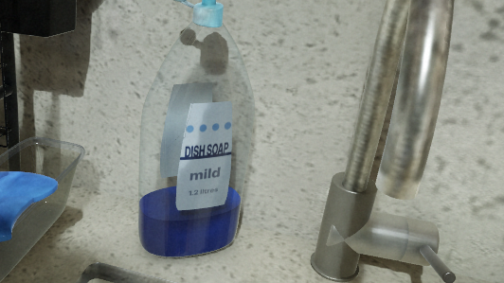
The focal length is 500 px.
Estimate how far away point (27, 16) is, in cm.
48.6
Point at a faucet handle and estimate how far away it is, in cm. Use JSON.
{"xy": [423, 245], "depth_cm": 51.5}
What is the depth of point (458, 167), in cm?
53.9
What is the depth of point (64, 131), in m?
0.65
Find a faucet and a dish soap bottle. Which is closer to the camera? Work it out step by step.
Faucet: at (410, 23), depth ≈ 29.0 cm
Dish soap bottle: at (194, 215), depth ≈ 54.0 cm
Comparison: 29.0 < 54.0
Answer: faucet
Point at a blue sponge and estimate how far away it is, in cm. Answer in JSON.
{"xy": [4, 200], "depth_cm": 47.2}
